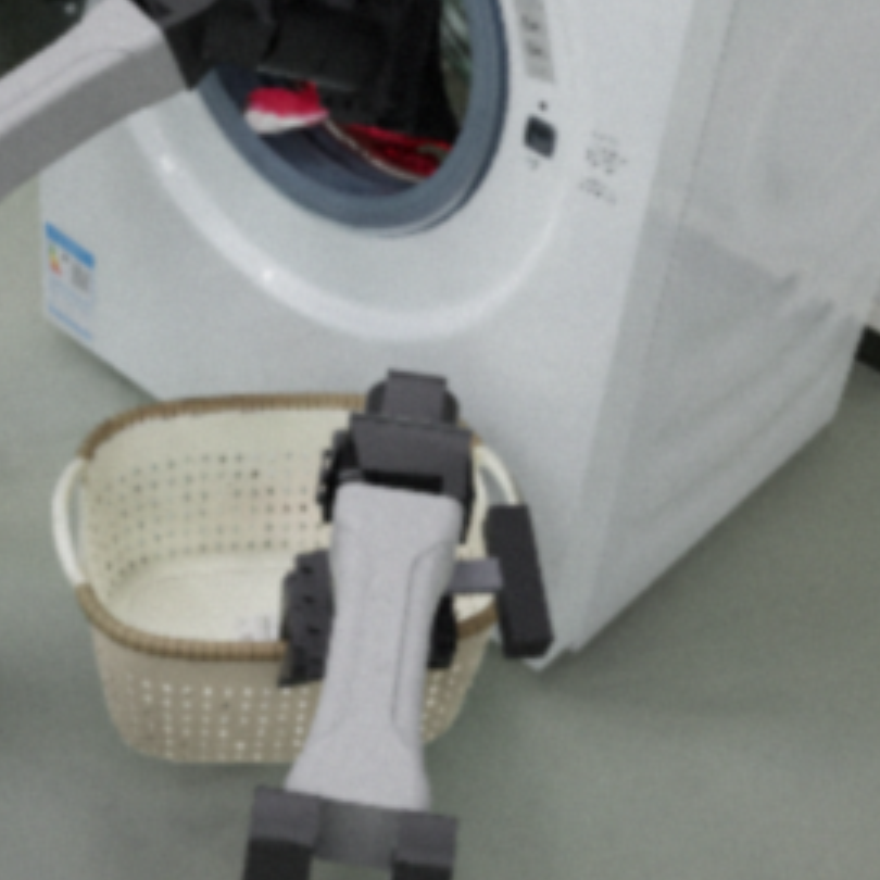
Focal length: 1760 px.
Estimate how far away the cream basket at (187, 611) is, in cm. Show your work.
Physical size: about 25.9 cm
Opposite edges: (163, 758), (217, 394)
Size in the image = sqrt((217 - 163)^2 + (758 - 394)^2) = 368 px
Distance = focal length * physical size / size in the image = 1760 * 25.9 / 368 = 123.9 cm
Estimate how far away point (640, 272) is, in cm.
115.6
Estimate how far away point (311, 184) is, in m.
1.359
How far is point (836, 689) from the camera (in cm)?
144.2
